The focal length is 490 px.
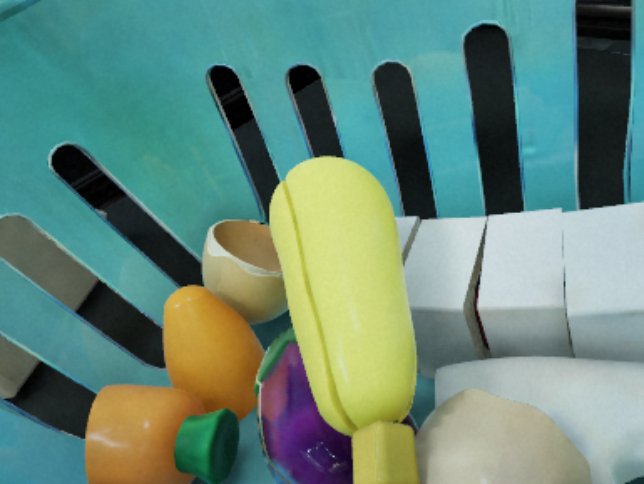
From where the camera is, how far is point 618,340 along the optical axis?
0.349 ft

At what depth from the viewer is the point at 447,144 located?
16.4cm

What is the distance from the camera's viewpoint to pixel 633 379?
0.333ft

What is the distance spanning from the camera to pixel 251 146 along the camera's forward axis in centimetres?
35.6

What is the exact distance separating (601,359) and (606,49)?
228 millimetres

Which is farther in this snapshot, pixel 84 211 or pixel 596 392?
pixel 84 211

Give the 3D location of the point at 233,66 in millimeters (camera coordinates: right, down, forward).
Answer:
(-30, -63, 186)

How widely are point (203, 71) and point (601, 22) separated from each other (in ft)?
0.79

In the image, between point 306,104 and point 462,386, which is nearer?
point 462,386

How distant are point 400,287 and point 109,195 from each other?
31.2 cm

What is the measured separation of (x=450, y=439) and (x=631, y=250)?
6.5 cm

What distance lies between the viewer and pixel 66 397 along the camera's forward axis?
228 millimetres

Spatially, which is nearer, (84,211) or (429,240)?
(429,240)

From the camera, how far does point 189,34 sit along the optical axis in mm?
185

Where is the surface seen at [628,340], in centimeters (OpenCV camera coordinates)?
(7.3, 2.4, 10.5)

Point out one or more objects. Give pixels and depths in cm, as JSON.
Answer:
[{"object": "white block", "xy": [621, 307], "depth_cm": 10.0}, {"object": "white toy jug", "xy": [631, 436], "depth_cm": 9.4}, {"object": "yellow toy", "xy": [337, 290], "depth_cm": 10.4}, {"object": "orange carrot", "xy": [143, 441], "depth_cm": 14.2}]

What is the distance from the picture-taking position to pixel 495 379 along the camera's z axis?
4.34 inches

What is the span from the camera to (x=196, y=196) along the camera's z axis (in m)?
0.22
